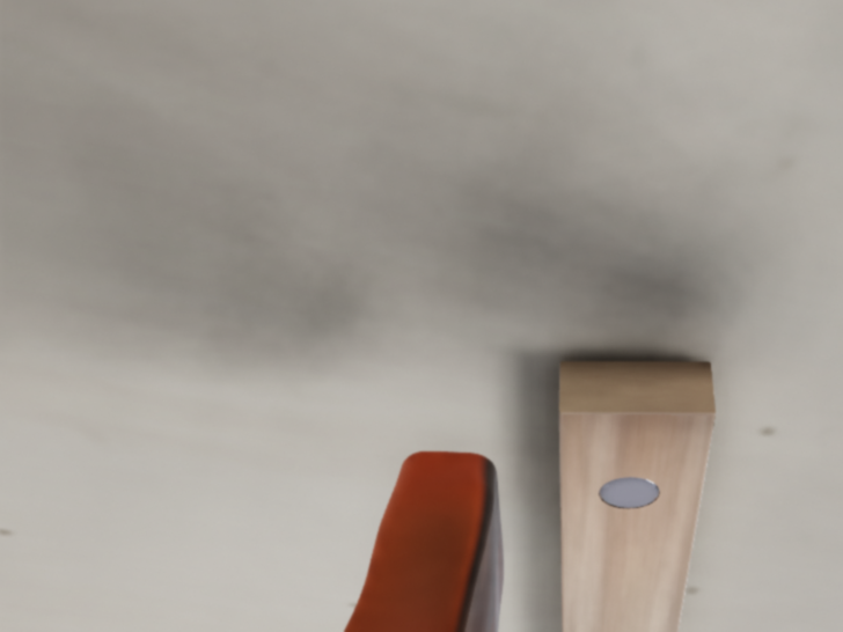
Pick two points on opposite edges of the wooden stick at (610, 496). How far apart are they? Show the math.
Real size ≈ 1.8 cm
Opposite edges: (560, 496), (701, 496)
Apparent size = 701 − 560 = 141 px
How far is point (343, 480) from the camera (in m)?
0.152
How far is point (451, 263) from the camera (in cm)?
11.9
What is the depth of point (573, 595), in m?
0.161
